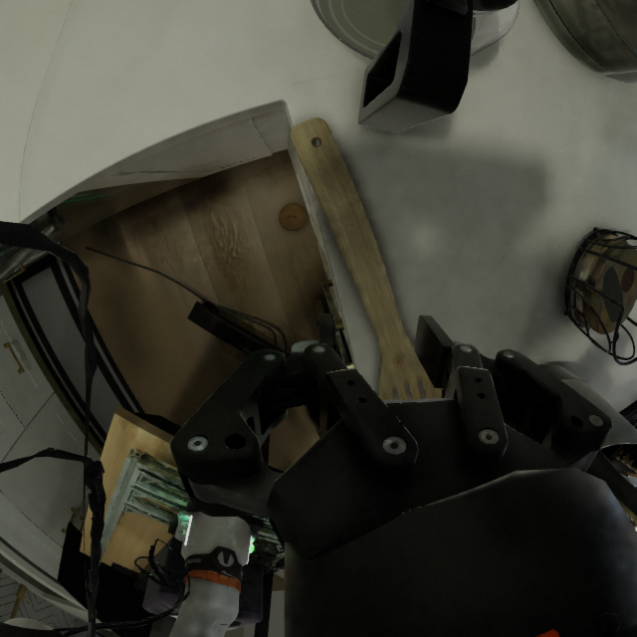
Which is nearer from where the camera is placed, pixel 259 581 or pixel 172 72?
pixel 172 72

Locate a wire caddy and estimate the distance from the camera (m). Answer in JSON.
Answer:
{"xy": [622, 263], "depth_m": 0.189}

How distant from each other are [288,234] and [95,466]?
1.088 metres

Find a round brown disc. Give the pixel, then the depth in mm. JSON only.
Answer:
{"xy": [289, 221], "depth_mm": 1092}

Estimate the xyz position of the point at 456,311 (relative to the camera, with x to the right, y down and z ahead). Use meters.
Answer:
(0.120, -0.006, 0.265)

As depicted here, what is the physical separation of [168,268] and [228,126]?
0.945 metres

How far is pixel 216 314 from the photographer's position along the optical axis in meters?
1.133

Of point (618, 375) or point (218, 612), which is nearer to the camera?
point (618, 375)

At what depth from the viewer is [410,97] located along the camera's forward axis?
0.367 ft

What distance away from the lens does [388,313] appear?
253mm

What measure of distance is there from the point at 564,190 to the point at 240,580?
2.639 ft

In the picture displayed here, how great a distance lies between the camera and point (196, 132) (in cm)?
20.4

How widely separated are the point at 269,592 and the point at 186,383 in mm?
941

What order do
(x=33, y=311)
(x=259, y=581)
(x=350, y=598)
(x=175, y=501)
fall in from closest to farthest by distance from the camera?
(x=350, y=598) → (x=175, y=501) → (x=259, y=581) → (x=33, y=311)

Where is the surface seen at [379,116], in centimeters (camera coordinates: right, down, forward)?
(3.4, -11.2, 15.4)

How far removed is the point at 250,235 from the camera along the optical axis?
110.9cm

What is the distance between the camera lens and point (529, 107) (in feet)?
0.629

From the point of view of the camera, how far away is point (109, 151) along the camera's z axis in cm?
18.5

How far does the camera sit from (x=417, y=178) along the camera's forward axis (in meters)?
0.216

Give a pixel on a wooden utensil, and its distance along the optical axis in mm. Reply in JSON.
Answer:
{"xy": [354, 222], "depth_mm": 220}
